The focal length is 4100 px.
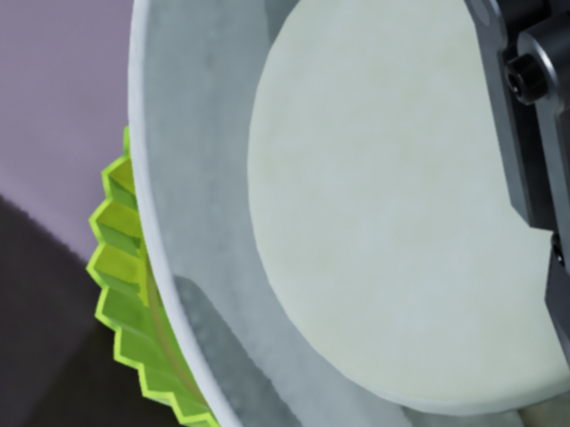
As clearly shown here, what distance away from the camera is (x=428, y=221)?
573mm

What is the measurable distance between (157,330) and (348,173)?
0.212 m

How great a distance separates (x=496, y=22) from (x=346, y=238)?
0.383ft

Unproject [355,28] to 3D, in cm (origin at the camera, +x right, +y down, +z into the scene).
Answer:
(1.0, -2.6, 58.3)

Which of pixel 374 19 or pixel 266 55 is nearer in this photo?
pixel 374 19

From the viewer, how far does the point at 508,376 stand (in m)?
0.564

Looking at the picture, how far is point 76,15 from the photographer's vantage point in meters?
0.826

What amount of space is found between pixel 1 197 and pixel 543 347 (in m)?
0.279

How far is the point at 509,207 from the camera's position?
56.9cm

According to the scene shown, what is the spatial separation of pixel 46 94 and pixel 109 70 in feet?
0.047

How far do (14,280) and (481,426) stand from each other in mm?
151

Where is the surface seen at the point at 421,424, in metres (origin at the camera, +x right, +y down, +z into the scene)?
(0.022, 0.035, 0.672)

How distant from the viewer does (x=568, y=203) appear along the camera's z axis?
0.472 m

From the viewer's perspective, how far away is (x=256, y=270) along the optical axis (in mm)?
638

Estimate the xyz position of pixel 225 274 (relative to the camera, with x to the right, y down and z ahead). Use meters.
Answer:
(-0.009, 0.009, 0.628)

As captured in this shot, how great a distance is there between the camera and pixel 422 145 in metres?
0.576

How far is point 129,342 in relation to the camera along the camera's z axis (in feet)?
2.527

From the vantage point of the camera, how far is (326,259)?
0.578m

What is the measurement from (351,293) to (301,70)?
3.4 centimetres
